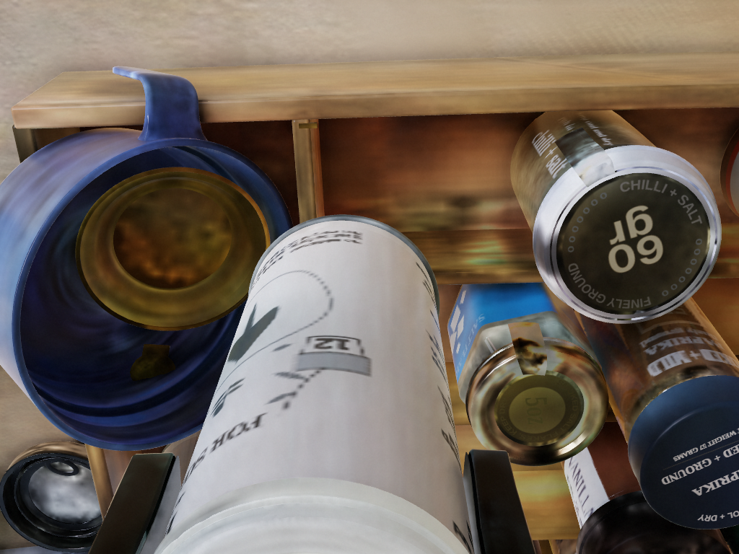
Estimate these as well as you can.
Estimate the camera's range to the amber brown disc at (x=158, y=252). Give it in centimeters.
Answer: Its depth is about 29.9 cm.
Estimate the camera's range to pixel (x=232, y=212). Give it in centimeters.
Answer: Its depth is about 30.0 cm.
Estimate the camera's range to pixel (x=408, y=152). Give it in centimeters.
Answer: Its depth is about 31.6 cm.
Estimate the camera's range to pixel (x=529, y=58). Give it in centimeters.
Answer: Its depth is about 30.4 cm.
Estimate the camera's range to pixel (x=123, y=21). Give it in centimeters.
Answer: Its depth is about 30.2 cm.
